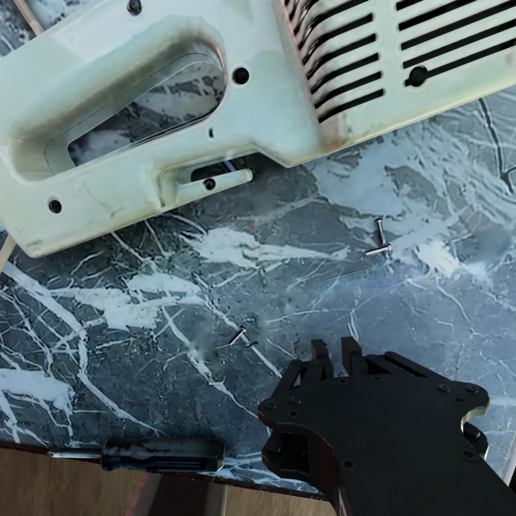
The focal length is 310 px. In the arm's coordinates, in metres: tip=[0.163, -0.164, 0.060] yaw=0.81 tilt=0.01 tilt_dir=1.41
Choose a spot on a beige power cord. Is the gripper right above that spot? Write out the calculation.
Beige power cord: at (36, 24)
Going straight down, the gripper lands at: (324, 336)
Gap right in the image ~ -0.156 m
Gap up in the image ~ 0.204 m
Image right, in the arm's axes = (cos(yaw), sin(yaw)) = (cos(0.81), sin(0.81)) = (0.689, 0.724)
Image up, in the arm's axes = (-sin(yaw), cos(yaw)) = (-0.724, 0.689)
Move = gap right * image right + gap up * image up = -0.156 * (0.689, 0.724) + 0.204 * (-0.724, 0.689) = (-0.255, 0.028) m
New position = tip + move = (0.163, -0.164) + (-0.255, 0.028) = (-0.092, -0.136) m
Length of the move = sqrt((-0.255)**2 + 0.028**2) = 0.257 m
Lined up (within 0.02 m)? 0.257 >= 0.02, so no
